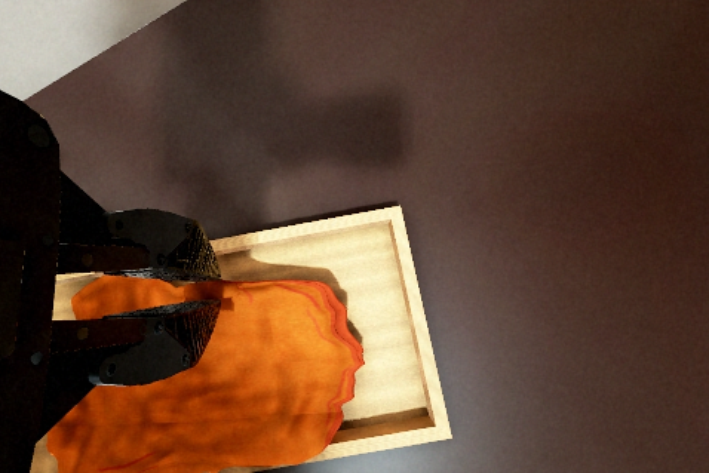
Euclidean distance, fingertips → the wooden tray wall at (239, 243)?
0.039m
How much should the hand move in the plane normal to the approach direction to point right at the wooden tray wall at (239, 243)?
0.006m right, 0.032m up
